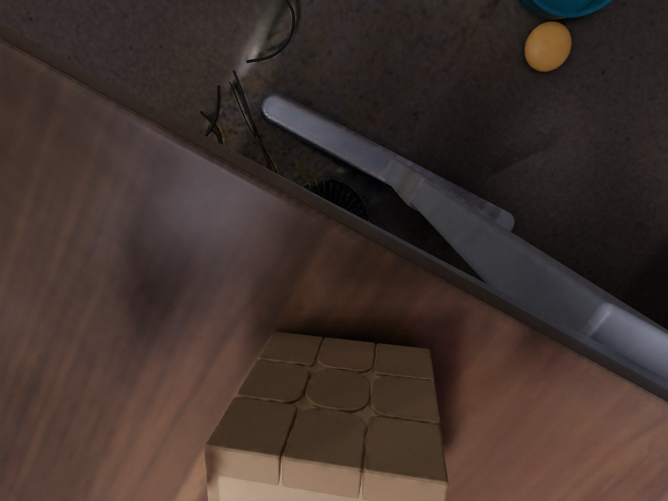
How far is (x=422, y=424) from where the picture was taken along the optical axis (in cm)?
10.1

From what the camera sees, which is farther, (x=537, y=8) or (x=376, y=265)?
(x=537, y=8)

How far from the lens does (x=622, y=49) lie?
2.948ft

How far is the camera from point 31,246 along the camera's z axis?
5.31 inches

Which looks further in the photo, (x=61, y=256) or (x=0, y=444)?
(x=0, y=444)

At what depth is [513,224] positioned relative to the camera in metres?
0.99

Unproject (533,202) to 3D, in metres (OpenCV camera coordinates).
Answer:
(0.498, -0.119, 1.004)

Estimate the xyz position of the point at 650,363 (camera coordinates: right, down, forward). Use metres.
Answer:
(0.160, 0.057, 0.204)

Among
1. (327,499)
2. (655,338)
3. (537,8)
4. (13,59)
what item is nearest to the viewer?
(327,499)

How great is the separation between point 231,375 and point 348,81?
0.89 metres

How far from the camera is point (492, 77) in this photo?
918mm

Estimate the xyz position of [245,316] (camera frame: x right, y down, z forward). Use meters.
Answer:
(-0.031, 0.023, 0.142)

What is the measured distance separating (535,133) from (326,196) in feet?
1.70

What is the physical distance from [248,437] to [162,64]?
1012mm

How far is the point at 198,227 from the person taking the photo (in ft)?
0.43

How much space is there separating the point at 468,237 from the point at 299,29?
73.0 centimetres

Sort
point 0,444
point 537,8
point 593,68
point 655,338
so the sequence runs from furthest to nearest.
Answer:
point 593,68
point 537,8
point 655,338
point 0,444

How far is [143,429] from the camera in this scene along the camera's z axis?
157mm

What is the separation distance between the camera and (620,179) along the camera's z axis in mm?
985

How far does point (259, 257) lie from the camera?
13.5cm

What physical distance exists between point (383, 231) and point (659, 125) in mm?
1104

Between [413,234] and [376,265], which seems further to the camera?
[413,234]

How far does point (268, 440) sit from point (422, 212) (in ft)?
1.56
